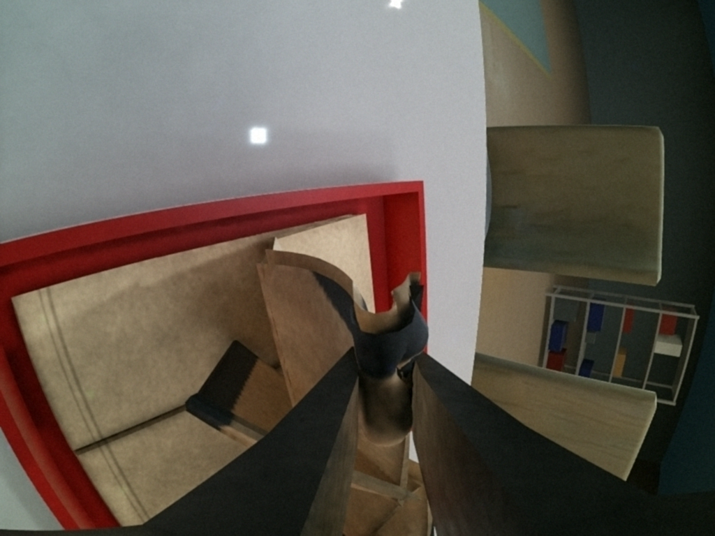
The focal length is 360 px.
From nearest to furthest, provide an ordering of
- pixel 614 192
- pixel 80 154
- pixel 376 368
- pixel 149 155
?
pixel 376 368 → pixel 80 154 → pixel 149 155 → pixel 614 192

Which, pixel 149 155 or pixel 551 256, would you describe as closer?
pixel 149 155

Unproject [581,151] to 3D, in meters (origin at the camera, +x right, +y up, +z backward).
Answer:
(0.670, 0.347, -0.908)

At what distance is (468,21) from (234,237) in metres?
0.42

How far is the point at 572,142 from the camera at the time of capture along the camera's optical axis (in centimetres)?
91.3

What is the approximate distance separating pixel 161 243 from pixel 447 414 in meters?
0.17

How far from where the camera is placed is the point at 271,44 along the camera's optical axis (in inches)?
7.89

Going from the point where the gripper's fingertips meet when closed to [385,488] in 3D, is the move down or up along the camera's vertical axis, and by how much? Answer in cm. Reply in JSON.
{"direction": "down", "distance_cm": 4.6}

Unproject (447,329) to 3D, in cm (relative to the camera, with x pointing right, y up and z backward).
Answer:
(10.4, -7.2, -41.0)

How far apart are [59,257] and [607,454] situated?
0.99m

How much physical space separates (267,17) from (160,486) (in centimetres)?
29.7

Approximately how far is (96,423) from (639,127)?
1.22 meters

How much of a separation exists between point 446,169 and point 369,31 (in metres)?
0.17

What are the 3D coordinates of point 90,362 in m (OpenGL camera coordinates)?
(-0.126, -0.045, -0.136)

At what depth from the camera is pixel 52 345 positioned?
0.399ft

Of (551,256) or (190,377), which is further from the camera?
(551,256)

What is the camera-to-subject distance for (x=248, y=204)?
0.17 metres

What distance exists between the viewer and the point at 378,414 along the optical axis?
69mm

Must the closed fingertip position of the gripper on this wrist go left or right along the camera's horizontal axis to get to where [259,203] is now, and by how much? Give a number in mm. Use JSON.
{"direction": "left", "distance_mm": 53}

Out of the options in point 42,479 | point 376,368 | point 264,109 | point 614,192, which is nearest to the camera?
point 376,368

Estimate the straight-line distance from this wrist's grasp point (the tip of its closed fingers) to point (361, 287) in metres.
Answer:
0.17

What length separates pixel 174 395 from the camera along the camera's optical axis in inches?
6.72

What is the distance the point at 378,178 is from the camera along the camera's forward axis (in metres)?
0.29

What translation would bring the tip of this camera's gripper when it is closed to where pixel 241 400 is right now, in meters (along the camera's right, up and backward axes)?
(-0.056, -0.032, -0.059)

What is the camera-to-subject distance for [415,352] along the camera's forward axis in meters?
0.07

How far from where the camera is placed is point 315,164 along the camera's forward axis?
24.2 cm
